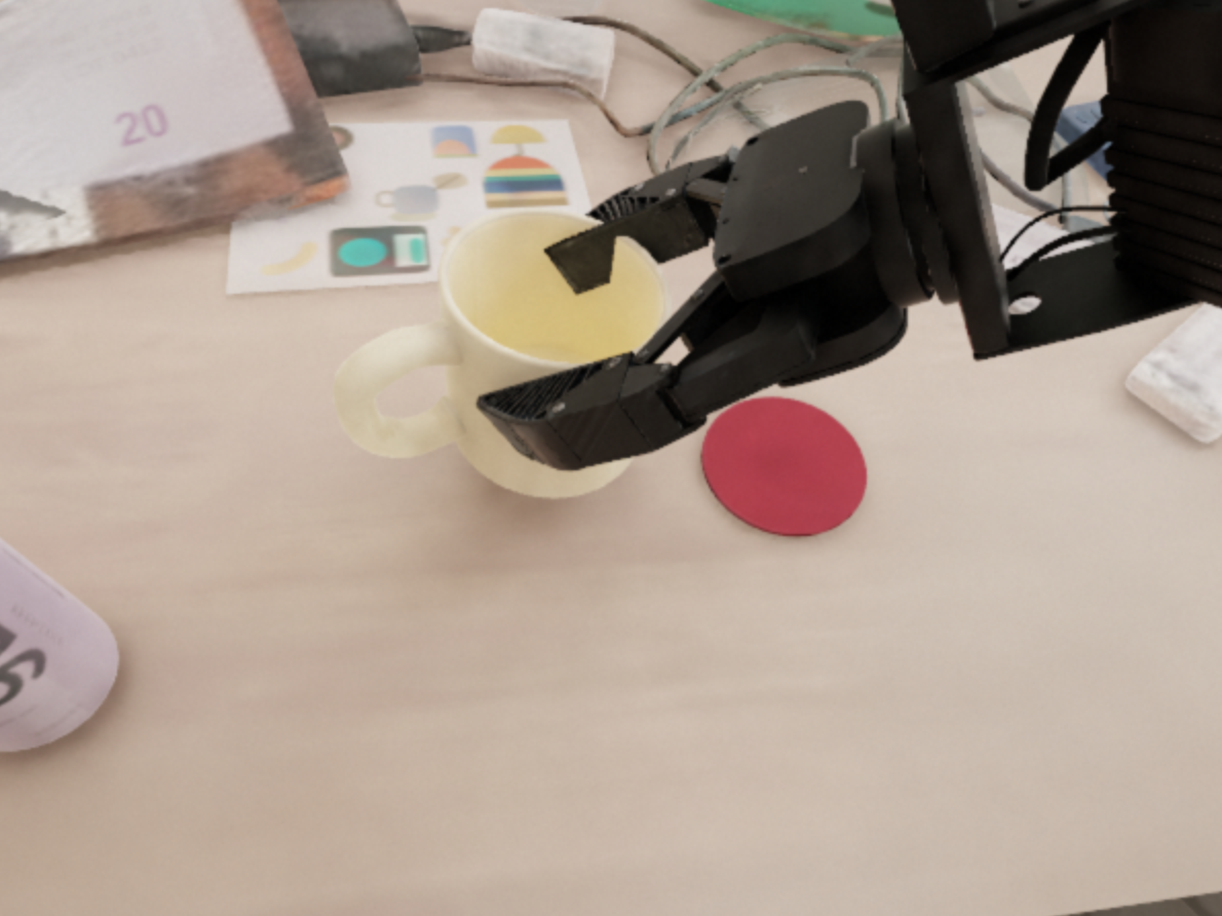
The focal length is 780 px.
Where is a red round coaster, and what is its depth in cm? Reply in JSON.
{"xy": [779, 473], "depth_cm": 41.3}
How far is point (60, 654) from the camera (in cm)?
28.3
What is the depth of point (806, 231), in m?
0.225
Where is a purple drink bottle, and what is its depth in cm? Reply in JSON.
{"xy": [11, 643], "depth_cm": 26.0}
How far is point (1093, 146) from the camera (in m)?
0.228
